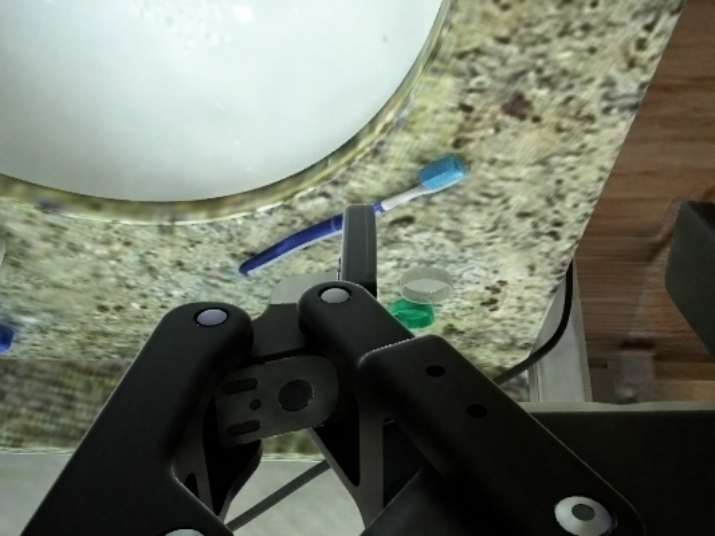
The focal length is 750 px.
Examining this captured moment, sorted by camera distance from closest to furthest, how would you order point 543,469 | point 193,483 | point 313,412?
point 543,469 → point 193,483 → point 313,412

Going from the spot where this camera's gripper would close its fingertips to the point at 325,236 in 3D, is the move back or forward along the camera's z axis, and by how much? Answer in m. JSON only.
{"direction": "forward", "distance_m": 0.282}

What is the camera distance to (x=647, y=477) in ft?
0.282

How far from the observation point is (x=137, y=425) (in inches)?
3.63

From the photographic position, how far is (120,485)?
0.273 ft

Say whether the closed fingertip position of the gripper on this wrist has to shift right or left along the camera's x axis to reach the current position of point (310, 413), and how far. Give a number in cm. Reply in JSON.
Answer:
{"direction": "left", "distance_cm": 4.4}

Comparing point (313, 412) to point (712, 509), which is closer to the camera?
point (712, 509)

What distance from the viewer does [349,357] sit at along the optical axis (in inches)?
4.11

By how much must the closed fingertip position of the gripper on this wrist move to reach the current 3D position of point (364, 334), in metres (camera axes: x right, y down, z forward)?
(-0.035, 0.018, -0.061)

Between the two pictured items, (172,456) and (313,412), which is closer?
(172,456)

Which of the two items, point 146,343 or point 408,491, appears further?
point 146,343

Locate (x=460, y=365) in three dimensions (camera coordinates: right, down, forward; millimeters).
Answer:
(13, 12, 95)

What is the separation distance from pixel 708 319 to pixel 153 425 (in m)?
0.107

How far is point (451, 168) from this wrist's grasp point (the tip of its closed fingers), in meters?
0.225

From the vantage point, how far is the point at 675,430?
93 millimetres

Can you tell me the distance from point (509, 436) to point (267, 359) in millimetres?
44

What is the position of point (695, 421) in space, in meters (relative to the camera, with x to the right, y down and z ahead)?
(0.043, 0.019, 0.094)

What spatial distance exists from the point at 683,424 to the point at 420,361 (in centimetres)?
3.4

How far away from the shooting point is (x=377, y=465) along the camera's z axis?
102 mm

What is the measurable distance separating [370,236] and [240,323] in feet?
0.129

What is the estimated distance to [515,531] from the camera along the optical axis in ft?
0.240

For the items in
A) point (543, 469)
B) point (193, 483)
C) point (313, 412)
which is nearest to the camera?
point (543, 469)

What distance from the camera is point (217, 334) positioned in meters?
0.110

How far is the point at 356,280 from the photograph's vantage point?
12.9 centimetres

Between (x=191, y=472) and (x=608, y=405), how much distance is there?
0.055 meters

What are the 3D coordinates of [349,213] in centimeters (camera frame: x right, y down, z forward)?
(-0.2, -1.1, 15.3)
